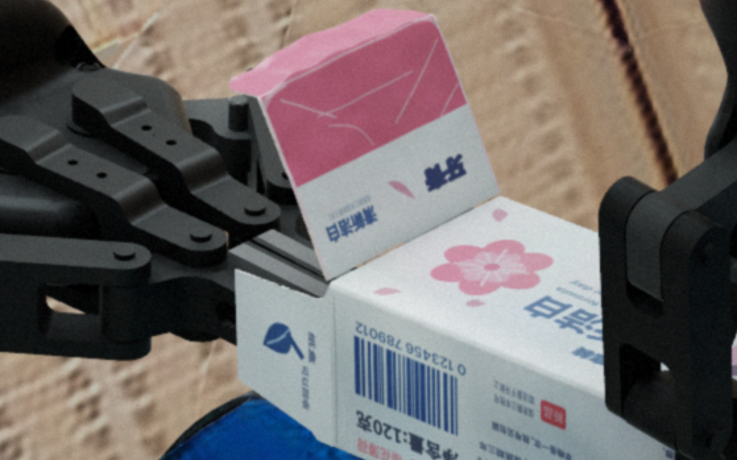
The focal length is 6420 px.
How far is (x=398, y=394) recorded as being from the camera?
139.3cm

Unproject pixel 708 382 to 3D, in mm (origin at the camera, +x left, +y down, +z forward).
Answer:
(-68, 30, 1275)

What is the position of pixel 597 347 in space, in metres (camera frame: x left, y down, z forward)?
(-0.049, 0.025, 1.365)

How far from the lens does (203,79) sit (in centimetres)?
243.9

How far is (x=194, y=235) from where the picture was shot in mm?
1449

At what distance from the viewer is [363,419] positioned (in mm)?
1405

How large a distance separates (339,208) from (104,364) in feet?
3.27

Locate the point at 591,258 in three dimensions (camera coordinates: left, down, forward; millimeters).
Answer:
(-49, 6, 1402)

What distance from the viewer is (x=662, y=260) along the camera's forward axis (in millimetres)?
1257

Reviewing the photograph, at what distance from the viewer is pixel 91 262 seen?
144.1 cm

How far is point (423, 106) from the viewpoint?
1.42 metres

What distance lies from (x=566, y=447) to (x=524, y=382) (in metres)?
0.02

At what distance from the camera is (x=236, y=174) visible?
1.51 m

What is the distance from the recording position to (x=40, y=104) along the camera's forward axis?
1.51 m
